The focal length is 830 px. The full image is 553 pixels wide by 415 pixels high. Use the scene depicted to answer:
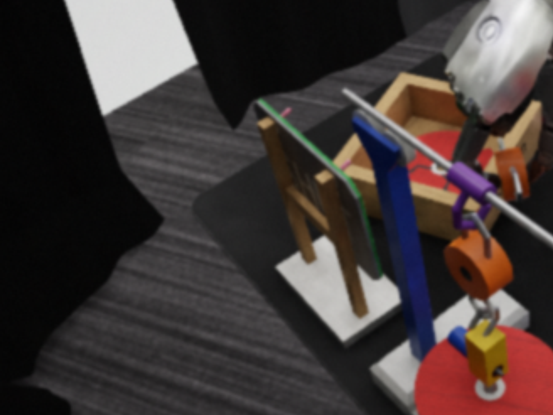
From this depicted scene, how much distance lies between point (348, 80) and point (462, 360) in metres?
1.73

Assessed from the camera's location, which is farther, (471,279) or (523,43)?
(523,43)

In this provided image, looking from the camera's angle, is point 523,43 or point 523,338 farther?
point 523,338

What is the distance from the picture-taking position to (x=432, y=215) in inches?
34.01

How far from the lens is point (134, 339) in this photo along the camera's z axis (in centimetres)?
187.2

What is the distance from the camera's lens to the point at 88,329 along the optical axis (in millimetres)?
1925

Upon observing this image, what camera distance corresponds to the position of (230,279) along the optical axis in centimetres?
192.9

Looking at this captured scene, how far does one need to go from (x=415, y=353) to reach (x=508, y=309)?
0.10 meters

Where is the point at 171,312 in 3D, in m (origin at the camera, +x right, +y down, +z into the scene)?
(-0.234, 0.238, 1.901)

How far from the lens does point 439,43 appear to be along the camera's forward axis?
7.762 ft

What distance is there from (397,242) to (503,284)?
0.368ft

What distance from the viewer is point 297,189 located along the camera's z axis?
2.690 feet

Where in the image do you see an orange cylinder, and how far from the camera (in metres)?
(510, 174), 0.698 metres

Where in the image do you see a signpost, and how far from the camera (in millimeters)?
(334, 260), 880 millimeters

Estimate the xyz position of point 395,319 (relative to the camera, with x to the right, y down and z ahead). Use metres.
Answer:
(0.119, 0.113, 0.825)

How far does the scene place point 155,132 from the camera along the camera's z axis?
2373mm

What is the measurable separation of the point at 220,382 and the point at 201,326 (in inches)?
6.31

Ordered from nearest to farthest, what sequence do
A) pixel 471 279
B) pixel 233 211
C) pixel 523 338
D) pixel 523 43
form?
pixel 471 279 → pixel 523 43 → pixel 523 338 → pixel 233 211

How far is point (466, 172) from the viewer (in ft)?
1.62
